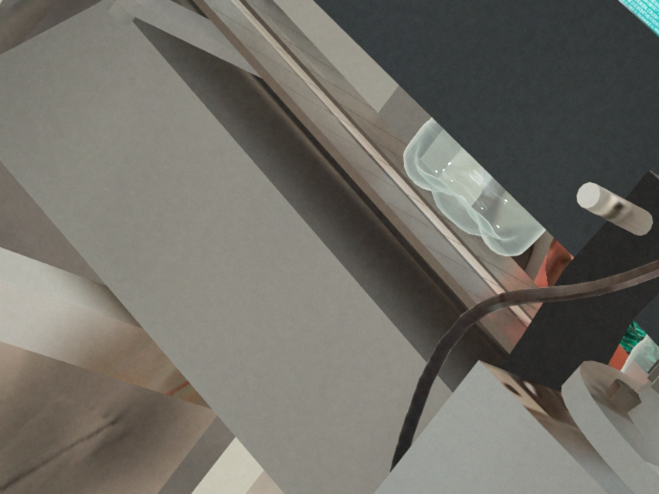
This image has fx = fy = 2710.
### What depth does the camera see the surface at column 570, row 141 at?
Approx. 150 centimetres

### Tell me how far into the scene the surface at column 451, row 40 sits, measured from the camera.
Approx. 156 centimetres

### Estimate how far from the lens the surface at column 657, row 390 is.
Approx. 114 centimetres

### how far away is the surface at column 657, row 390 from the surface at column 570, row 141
Approx. 37 centimetres

